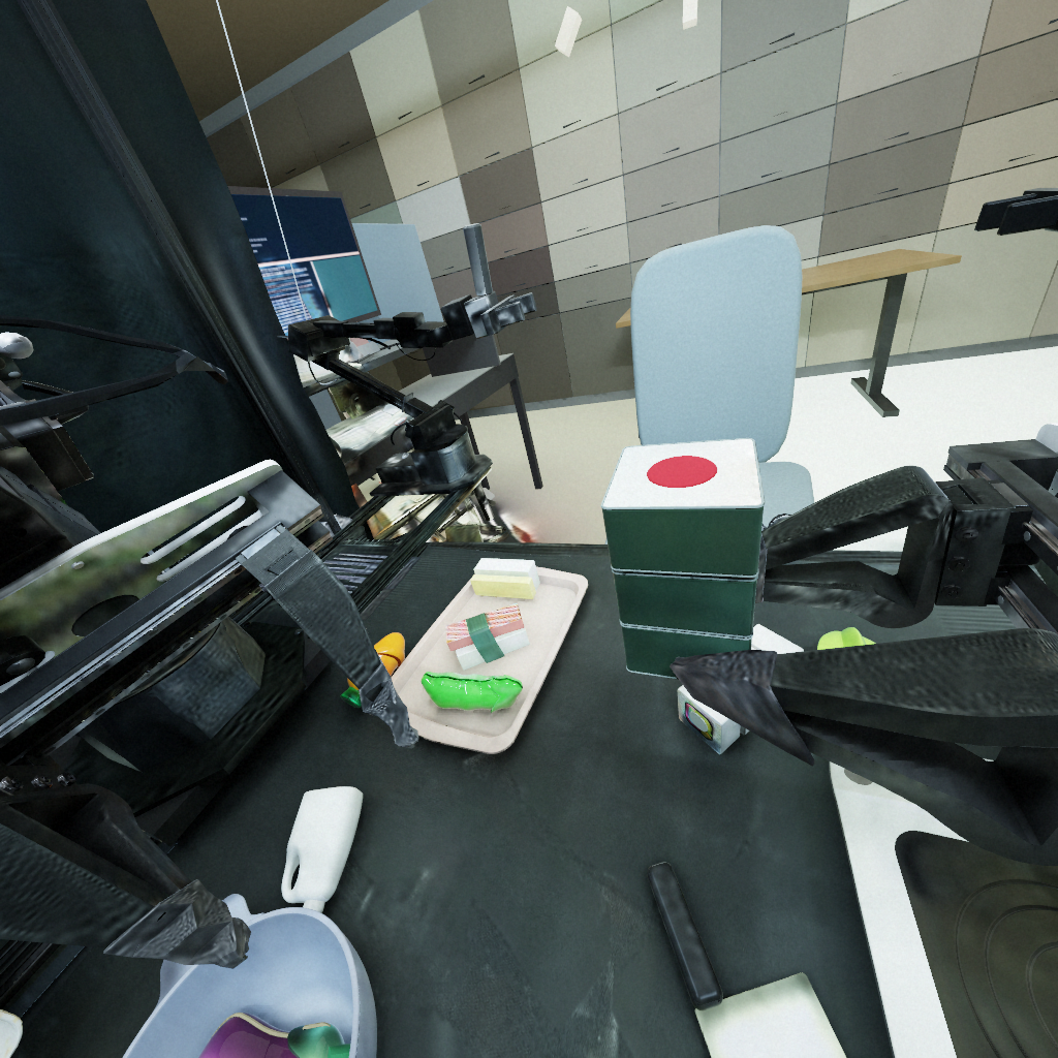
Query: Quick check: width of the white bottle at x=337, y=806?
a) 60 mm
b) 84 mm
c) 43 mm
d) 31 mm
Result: c
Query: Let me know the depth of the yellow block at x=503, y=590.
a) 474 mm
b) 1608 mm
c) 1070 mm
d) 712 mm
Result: a
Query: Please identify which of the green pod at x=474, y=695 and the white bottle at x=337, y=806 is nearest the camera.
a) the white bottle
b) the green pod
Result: a
